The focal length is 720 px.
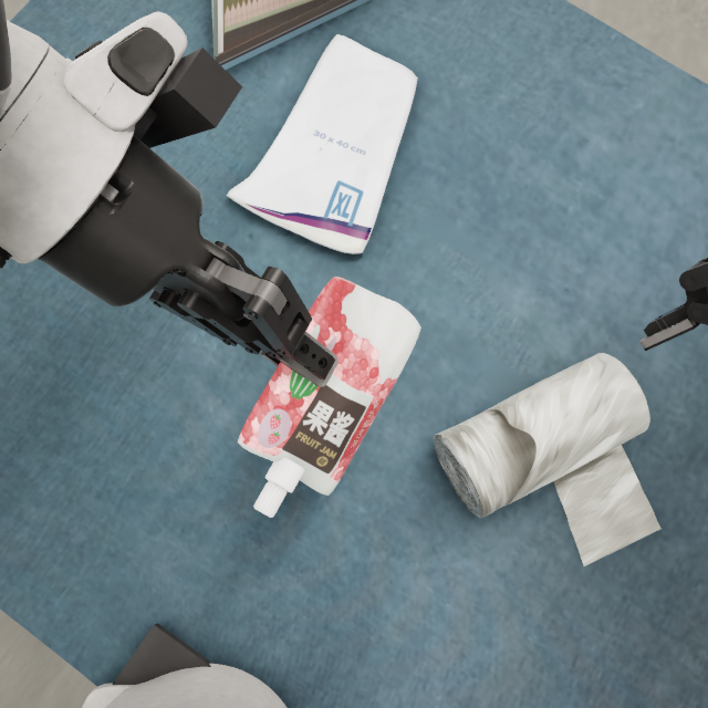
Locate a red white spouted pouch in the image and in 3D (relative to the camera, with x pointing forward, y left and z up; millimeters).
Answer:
[368,351], at (457, -9, 2)

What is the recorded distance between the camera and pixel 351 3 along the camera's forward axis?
2.149 feet

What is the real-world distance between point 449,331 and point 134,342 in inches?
9.93

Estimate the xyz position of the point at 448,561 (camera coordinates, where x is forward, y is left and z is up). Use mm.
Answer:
(537, -70, -154)

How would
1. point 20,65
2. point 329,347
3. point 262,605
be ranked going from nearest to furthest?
point 20,65 → point 329,347 → point 262,605

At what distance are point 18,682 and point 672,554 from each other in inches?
42.69

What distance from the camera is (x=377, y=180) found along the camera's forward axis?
60.1 centimetres

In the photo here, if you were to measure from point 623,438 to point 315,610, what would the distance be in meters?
0.254

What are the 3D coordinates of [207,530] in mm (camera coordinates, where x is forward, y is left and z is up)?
(537, 109, -131)

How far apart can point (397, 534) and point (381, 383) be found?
0.453ft

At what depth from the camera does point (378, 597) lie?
1.733 feet

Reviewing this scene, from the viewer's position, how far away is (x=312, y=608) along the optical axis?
0.525 meters

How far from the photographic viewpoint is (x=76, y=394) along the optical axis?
22.07 inches

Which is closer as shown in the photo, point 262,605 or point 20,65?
point 20,65

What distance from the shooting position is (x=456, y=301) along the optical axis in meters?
0.591

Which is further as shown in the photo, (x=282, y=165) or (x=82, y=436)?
(x=282, y=165)

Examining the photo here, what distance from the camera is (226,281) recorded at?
1.153ft

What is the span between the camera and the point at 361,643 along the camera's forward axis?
520mm
